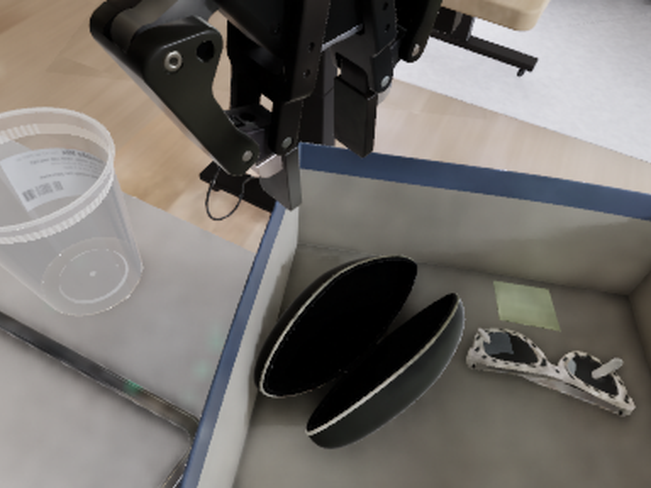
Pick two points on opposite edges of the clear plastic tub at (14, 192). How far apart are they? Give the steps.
Physical size ≈ 14.9 cm
Opposite edges: (4, 112), (51, 306)
Size in pixels = √((51 - 4)² + (306 - 112)²) = 200 px
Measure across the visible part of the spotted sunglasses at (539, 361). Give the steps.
Physical size ≈ 11.6 cm
Opposite edges: (473, 340), (625, 389)
Size in pixels = √((625 - 473)² + (389 - 340)²) = 160 px
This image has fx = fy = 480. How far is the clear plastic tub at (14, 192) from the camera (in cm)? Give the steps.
Distance from the camera = focal length × physical size / size in pixels = 480 × 14.9 / 200 = 35.8 cm
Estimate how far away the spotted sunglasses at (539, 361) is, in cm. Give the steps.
Distance from the camera = focal length × physical size / size in pixels = 480 × 11.6 / 160 = 34.8 cm
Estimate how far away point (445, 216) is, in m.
0.382
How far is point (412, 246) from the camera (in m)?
0.412
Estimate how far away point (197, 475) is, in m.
0.209
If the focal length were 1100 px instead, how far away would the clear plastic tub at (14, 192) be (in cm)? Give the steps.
Distance from the camera = focal length × physical size / size in pixels = 1100 × 14.9 / 200 = 82.0 cm
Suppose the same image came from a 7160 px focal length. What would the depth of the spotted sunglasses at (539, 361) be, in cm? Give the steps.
Distance from the camera = focal length × physical size / size in pixels = 7160 × 11.6 / 160 = 519.1 cm
